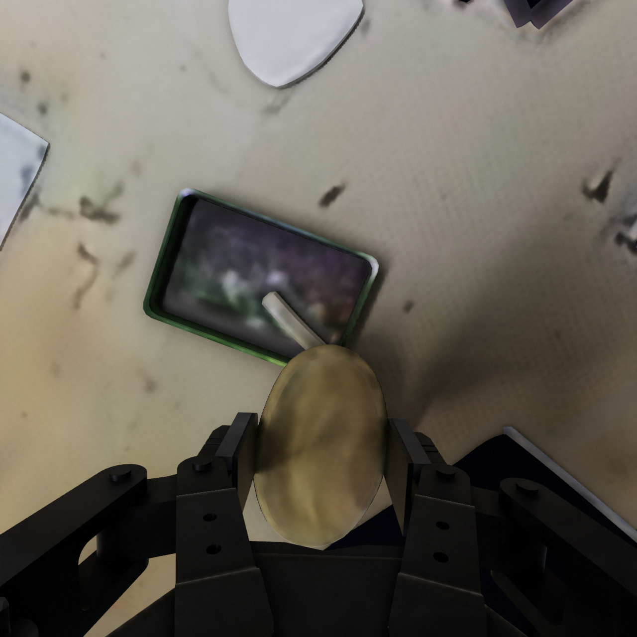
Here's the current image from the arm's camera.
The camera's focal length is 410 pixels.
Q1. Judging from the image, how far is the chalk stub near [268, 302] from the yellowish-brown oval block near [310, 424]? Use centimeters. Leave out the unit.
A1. 5.4

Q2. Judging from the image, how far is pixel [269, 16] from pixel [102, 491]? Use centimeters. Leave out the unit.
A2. 17.8

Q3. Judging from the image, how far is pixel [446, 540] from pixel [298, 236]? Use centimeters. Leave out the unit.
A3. 12.9

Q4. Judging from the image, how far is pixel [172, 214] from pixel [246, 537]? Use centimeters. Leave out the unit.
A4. 12.9

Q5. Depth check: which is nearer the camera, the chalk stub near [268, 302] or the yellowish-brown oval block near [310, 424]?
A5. yellowish-brown oval block

